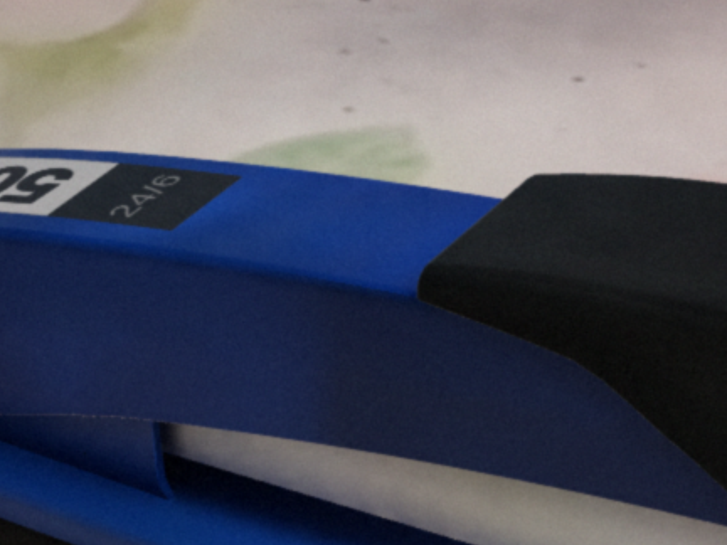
Query: Which one is deeper in the image, the surface at (290, 300) or the surface at (180, 133)?
Result: the surface at (180, 133)
Query: How much distance separates the camera from the surface at (682, 451)?
Result: 38.3 centimetres
Query: distance from camera to the surface at (631, 537)?
Result: 39.8 centimetres
